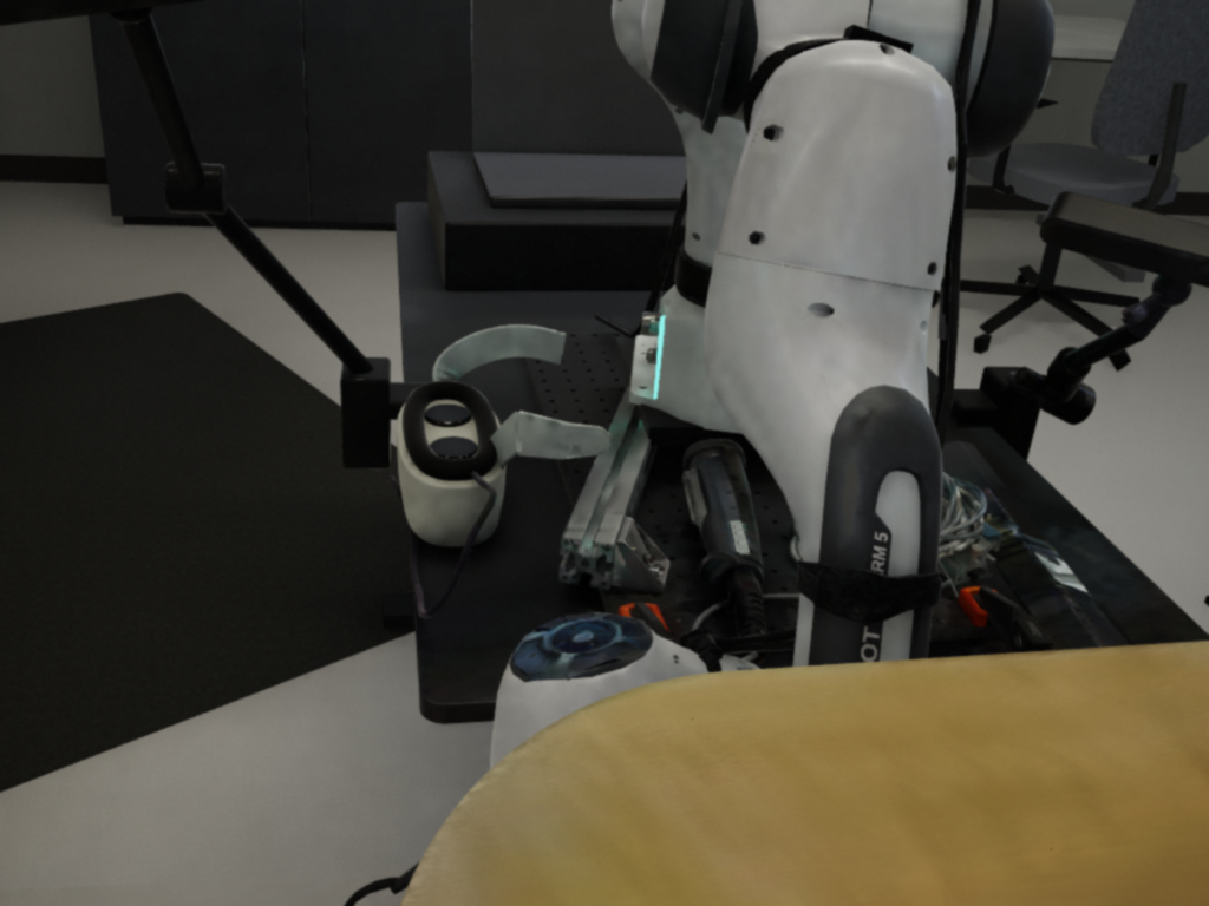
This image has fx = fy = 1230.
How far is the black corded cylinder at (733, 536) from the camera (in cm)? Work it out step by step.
True size ≈ 4.2 cm
Endpoints: (703, 542), (757, 532)
Apparent size = √((757 - 703)² + (542 - 532)²) = 55 px
Distance = focal length · true size / apparent size = 1230 · 4.2 / 55 = 93.9 cm
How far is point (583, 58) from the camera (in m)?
1.753
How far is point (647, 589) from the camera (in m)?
0.921
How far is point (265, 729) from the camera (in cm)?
182.6
